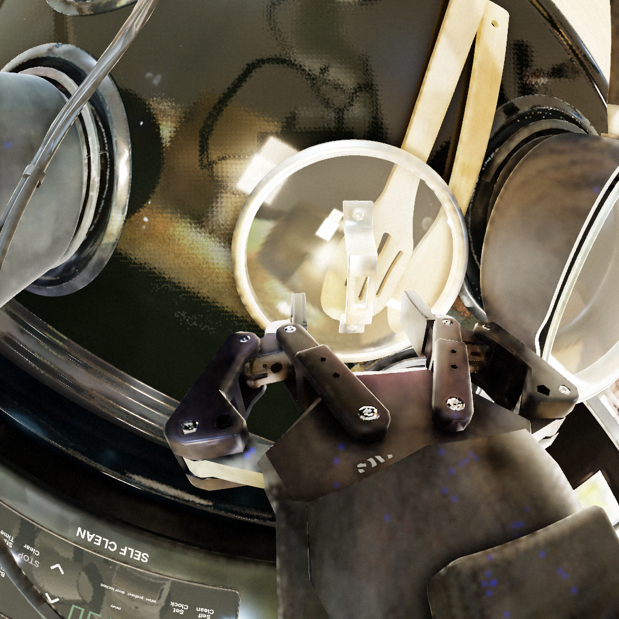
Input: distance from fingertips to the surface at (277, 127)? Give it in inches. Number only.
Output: 4.9
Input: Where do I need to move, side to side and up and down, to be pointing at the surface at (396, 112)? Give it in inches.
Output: right 1.4, then up 4.7
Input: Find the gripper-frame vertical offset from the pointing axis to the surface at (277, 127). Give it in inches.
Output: up 4.1
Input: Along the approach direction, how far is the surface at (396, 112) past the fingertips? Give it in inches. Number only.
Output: 2.2
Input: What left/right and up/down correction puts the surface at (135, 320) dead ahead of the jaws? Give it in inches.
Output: left 7.1, then down 1.7
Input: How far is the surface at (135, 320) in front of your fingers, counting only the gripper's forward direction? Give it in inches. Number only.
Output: 2.4
